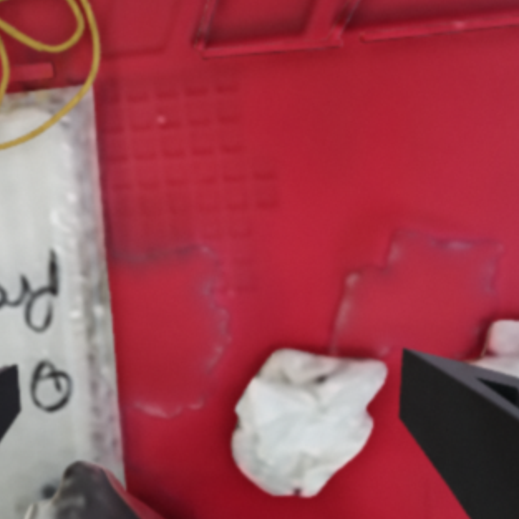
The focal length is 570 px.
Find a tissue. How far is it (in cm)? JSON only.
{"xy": [327, 395], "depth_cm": 17.2}
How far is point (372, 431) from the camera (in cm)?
18.4
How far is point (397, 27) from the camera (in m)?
0.153
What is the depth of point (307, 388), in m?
0.173
